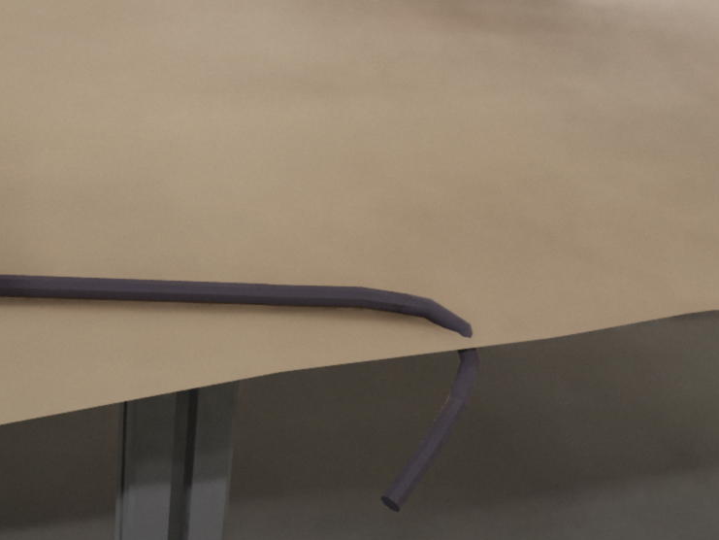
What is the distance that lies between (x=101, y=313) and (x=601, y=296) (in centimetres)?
14.9

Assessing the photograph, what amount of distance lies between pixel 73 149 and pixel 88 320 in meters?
0.11

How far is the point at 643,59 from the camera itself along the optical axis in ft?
1.86

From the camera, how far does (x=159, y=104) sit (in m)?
0.43

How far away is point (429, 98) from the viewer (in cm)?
47.3

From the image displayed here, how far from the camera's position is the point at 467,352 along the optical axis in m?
0.30

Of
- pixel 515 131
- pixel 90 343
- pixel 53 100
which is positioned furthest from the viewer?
pixel 515 131

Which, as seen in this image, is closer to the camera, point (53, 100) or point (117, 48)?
point (53, 100)

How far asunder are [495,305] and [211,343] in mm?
87

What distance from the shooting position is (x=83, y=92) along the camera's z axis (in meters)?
0.43

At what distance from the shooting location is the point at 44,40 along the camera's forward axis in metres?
0.48

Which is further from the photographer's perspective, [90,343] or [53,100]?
[53,100]

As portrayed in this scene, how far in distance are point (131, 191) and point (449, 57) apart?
223 mm

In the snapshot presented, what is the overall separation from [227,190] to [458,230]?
7.9 centimetres

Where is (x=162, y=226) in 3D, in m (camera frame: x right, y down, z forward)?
(-0.061, -0.013, 0.339)

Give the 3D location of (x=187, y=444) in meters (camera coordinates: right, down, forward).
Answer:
(-0.068, 0.069, 0.436)

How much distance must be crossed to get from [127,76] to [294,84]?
0.232 ft

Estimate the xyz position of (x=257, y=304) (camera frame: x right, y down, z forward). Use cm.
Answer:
(-2.8, 1.0, 30.4)

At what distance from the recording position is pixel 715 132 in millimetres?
480

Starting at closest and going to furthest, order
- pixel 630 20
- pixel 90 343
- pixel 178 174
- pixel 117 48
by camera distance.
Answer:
1. pixel 90 343
2. pixel 178 174
3. pixel 117 48
4. pixel 630 20

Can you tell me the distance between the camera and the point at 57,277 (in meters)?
0.29

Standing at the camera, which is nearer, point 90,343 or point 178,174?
point 90,343

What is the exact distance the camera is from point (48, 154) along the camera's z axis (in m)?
0.38
